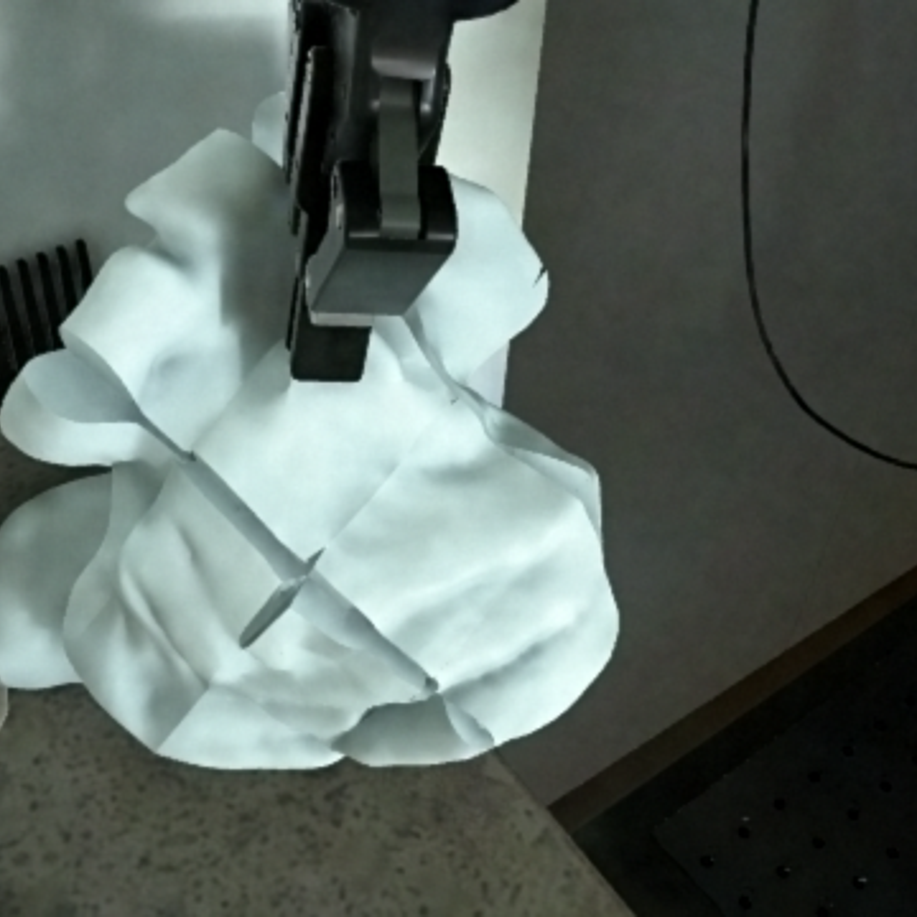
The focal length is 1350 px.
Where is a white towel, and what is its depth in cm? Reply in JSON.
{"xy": [413, 622], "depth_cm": 43.0}
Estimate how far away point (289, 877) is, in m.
0.508
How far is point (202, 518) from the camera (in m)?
0.423
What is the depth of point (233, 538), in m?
0.422
